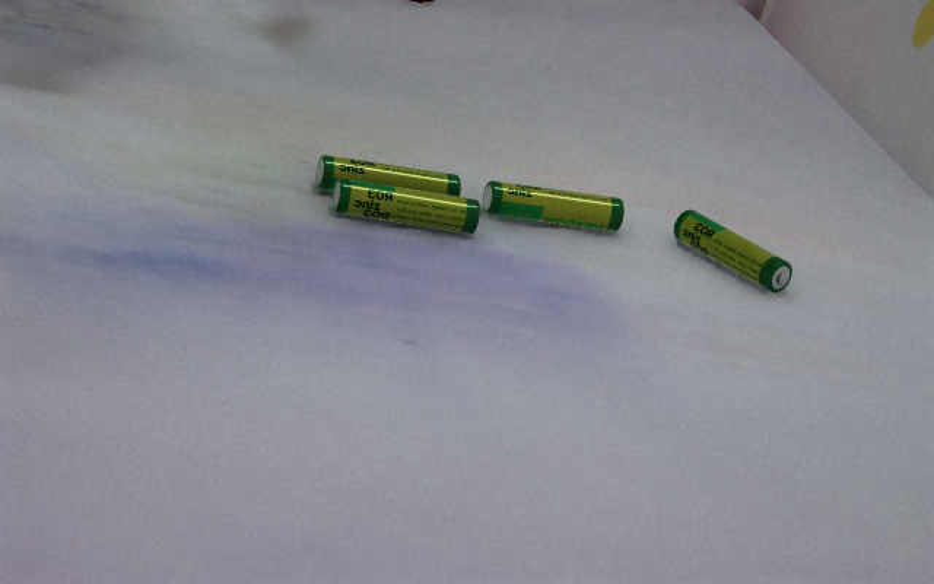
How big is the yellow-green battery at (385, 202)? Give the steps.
Actual span ≈ 4.4 cm
Endpoints: (332, 194), (479, 217)
Apparent span = √((479 - 332)² + (217 - 194)²) = 149 px
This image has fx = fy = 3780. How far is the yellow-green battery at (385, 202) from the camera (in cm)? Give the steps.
Distance = focal length × actual span / apparent span = 3780 × 4.4 / 149 = 111.6 cm
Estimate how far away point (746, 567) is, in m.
0.920
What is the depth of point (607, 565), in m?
0.901
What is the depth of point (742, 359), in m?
1.066
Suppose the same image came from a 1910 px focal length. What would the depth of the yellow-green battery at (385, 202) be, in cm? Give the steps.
Distance = focal length × actual span / apparent span = 1910 × 4.4 / 149 = 56.4 cm
